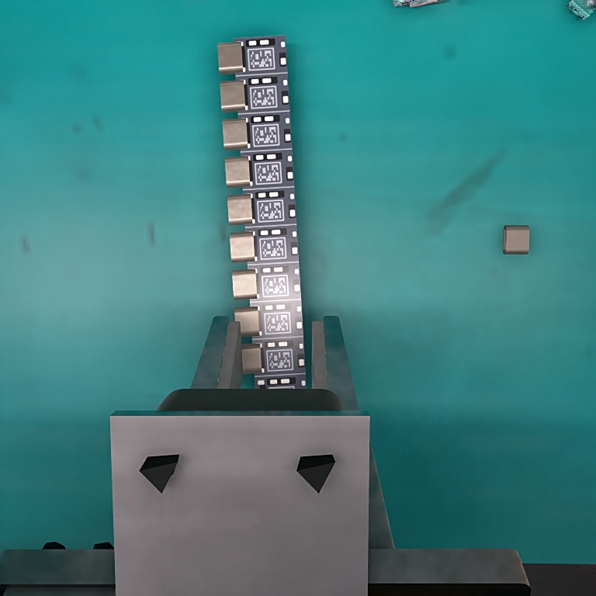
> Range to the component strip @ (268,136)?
about 0.180 meters
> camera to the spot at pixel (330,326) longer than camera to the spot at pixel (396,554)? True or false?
true
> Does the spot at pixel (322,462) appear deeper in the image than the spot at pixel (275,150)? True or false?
false
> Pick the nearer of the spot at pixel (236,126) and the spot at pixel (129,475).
the spot at pixel (129,475)
